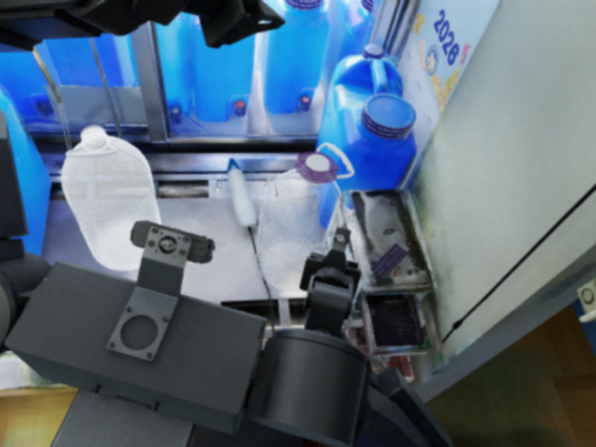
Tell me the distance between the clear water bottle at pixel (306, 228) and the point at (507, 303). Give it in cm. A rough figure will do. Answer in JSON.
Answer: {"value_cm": 40}
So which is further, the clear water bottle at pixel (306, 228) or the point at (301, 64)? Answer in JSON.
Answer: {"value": "point at (301, 64)"}
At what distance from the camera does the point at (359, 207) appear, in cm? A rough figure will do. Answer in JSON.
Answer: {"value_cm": 111}
